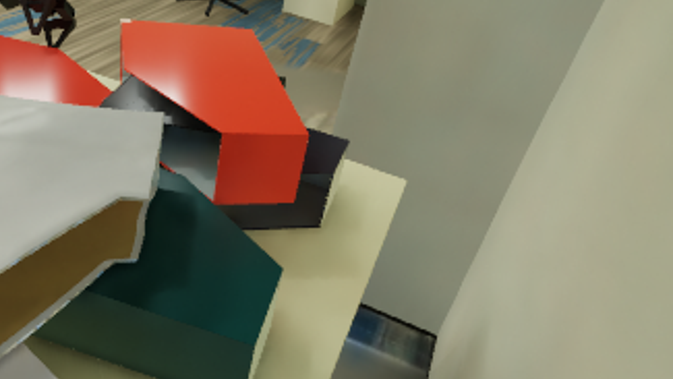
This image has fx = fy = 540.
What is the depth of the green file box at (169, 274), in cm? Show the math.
Real span: about 24.4 cm
Edge pixels: (136, 372), (199, 190)
Span in pixels = sqrt((199 - 136)^2 + (372 - 190)^2) = 193 px
Depth = focal length * real span / span in pixels = 540 * 24.4 / 193 = 68.3 cm
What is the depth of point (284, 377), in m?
0.676
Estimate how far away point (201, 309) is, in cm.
59.5
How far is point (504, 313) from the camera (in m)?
1.022
